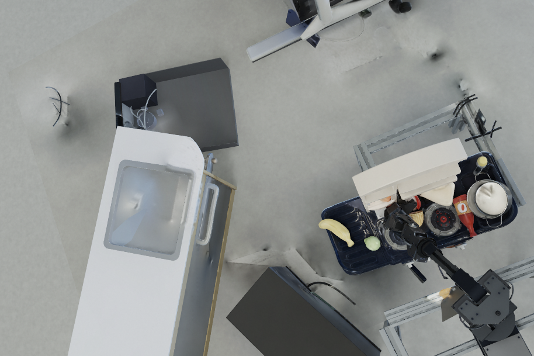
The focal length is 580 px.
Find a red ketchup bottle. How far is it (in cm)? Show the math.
Pixel: (461, 208)
Opposite edges: (458, 196), (473, 236)
Apparent span = sqrt((473 - 458)^2 + (236 - 196)^2) = 43 px
True span ≈ 10.1 cm
Distance from the camera = focal length * true span / apparent span = 580 * 10.1 / 43 = 136.2 cm
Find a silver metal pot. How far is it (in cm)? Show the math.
Pixel: (496, 205)
Opposite edges: (477, 216), (499, 182)
Apparent span = sqrt((499 - 477)^2 + (216 - 182)^2) = 40 px
True span ≈ 9.7 cm
Distance from the camera = focal length * true span / apparent span = 580 * 9.7 / 40 = 140.7 cm
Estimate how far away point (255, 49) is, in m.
2.21
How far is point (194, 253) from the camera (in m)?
1.82
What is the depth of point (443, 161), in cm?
116.6
